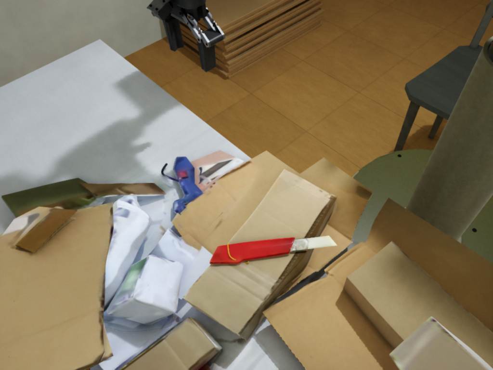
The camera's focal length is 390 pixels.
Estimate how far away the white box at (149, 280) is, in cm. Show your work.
Actual size ≈ 9.7 cm
Edge pixels: (138, 322), (156, 255)
Apparent size = √((156 − 138)² + (322 − 255)²) = 69 px
Distance from the camera = focal length × actual size ÷ apparent size = 390 × 9.7 ÷ 69 = 54.8 cm
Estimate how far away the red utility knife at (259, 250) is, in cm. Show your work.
Actual size ≈ 18.6 cm
Edge pixels: (212, 255), (335, 243)
Apparent size = √((335 − 212)² + (255 − 243)²) = 124 px
Distance from the camera = focal length × actual size ÷ apparent size = 390 × 18.6 ÷ 124 = 58.5 cm
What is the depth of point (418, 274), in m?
0.54
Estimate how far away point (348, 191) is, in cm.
70.5
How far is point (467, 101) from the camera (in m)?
0.73
